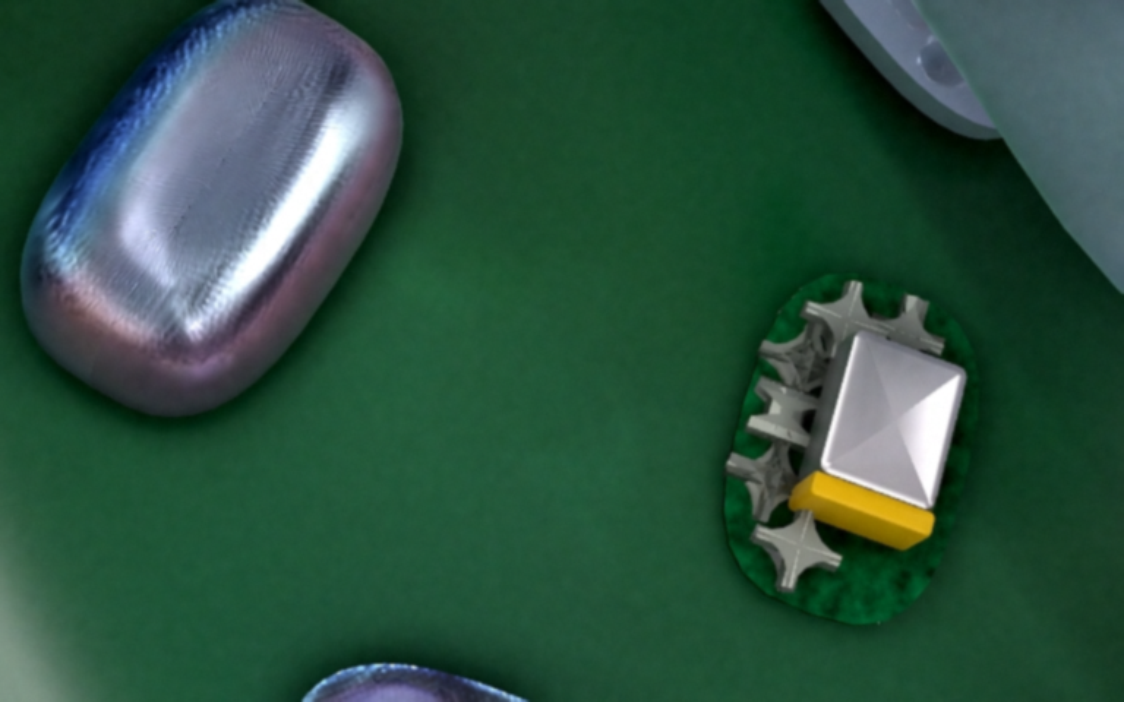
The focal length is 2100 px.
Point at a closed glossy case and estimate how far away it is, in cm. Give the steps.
Pixel: (215, 167)
Opposite edges: (87, 384), (339, 24)
Size in pixels = √((339 - 87)² + (384 - 24)²) = 439 px
Real size ≈ 6.2 cm
Depth = focal length × real size / size in pixels = 2100 × 6.2 / 439 = 29.7 cm
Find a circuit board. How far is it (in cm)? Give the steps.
Pixel: (859, 525)
Opposite edges: (804, 612), (898, 285)
Size in pixels = √((898 - 804)² + (612 - 285)²) = 340 px
Real size ≈ 5.4 cm
Depth = focal length × real size / size in pixels = 2100 × 5.4 / 340 = 33.4 cm
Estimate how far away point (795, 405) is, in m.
0.31
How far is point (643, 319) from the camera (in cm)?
31.6
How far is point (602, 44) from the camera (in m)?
0.33
